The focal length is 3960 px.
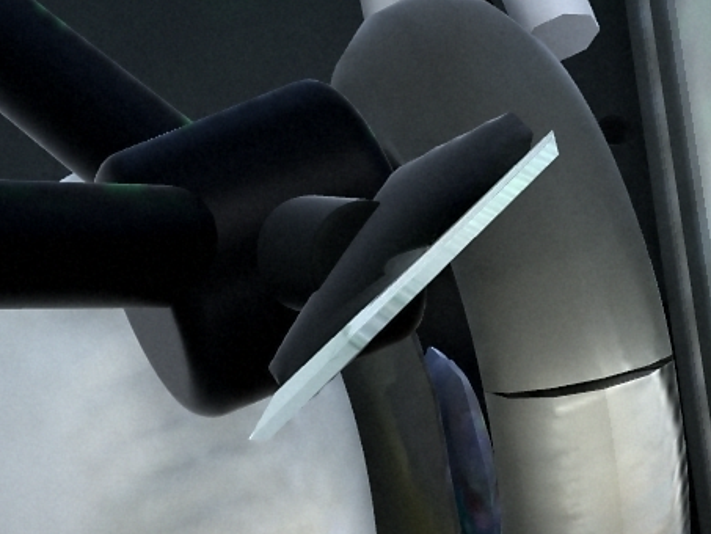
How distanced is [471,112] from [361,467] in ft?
0.169

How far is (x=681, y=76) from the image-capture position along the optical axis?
67.6 centimetres

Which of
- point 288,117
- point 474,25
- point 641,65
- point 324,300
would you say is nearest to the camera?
point 324,300

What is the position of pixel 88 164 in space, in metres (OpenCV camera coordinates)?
(-0.034, -0.013, 0.508)

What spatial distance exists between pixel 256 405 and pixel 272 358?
0.052 m

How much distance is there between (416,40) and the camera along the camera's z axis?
22.19 inches

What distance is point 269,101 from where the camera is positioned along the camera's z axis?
1.592 ft

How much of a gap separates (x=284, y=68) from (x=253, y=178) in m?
0.260

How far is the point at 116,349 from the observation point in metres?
0.534

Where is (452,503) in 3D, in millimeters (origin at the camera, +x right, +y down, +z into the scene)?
(14, 33, 552)

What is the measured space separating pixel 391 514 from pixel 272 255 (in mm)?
119

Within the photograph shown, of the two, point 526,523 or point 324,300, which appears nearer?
point 324,300

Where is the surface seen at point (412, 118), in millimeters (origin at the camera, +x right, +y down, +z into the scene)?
(8, -21, 554)

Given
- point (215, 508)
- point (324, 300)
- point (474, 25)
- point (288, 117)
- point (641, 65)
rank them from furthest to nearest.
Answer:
point (641, 65), point (474, 25), point (215, 508), point (288, 117), point (324, 300)

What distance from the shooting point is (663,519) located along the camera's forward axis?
1.768 feet

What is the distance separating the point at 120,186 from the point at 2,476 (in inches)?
3.86

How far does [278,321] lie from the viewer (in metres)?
0.475

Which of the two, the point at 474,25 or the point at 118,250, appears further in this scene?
the point at 474,25

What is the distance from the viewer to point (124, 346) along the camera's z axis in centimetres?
53.4

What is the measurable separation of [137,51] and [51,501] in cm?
20.8

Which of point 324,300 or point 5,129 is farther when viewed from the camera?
point 5,129

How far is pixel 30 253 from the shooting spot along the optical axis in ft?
1.455

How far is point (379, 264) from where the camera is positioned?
1.462 ft
